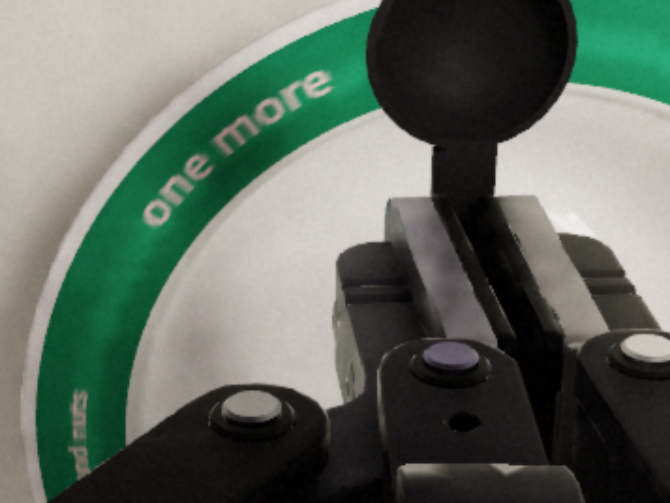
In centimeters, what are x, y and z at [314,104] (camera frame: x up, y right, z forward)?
(2.3, -0.3, 22.7)

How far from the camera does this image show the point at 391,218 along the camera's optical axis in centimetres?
16.2

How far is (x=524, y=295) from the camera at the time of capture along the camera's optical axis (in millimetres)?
141

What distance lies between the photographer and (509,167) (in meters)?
0.279

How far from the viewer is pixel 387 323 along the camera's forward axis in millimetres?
143

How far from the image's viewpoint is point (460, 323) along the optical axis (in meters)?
0.135

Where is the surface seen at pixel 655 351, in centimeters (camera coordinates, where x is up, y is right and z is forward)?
(-0.9, 2.7, 12.6)

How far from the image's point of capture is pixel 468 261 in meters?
0.147

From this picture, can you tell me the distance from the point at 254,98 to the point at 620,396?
11.5 cm

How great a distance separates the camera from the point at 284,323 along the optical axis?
289mm

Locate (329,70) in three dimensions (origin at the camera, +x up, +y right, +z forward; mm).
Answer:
(28, -1, 224)

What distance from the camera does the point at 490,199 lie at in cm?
16.2

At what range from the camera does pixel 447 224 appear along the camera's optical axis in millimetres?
155
